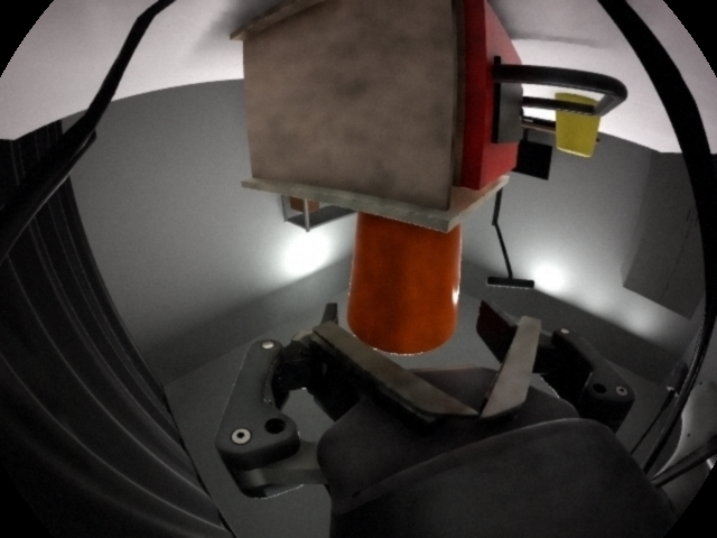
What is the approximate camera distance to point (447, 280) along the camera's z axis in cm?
14.6

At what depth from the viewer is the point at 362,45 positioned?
0.097 m

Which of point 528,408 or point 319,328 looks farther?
point 319,328

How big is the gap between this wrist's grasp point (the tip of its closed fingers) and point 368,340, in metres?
0.032

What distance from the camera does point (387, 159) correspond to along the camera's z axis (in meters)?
0.117

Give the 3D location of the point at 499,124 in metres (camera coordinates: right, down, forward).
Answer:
(0.059, -0.060, 0.096)

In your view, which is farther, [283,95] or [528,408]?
[283,95]

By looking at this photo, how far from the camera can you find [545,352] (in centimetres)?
10.6

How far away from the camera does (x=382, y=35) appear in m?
0.090

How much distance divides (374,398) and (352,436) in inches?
0.57

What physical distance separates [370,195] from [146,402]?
141.9 centimetres

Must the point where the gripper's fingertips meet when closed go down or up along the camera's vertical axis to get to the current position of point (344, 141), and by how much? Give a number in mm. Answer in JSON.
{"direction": "up", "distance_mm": 86}

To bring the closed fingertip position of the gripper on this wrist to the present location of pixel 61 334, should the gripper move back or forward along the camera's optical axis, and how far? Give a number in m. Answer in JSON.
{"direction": "forward", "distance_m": 0.258}

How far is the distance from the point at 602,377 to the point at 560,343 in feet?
0.105

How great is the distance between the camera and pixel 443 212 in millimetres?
110

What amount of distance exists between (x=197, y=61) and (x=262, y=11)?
11.2 cm

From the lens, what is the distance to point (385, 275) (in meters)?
0.143

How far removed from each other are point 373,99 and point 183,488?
123.1 centimetres

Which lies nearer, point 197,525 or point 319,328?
point 319,328

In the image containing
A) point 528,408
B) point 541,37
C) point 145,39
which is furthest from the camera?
point 541,37

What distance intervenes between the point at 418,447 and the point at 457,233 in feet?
0.359

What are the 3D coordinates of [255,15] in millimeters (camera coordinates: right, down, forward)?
(-60, -149, 108)

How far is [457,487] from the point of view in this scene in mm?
30

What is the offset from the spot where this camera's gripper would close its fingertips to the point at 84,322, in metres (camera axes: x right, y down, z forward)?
(-1.003, 0.165, 0.472)

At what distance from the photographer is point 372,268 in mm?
147

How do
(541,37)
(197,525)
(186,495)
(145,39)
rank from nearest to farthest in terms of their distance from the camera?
(145,39), (541,37), (197,525), (186,495)

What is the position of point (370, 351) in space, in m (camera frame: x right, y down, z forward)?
(0.004, 0.027, 0.089)
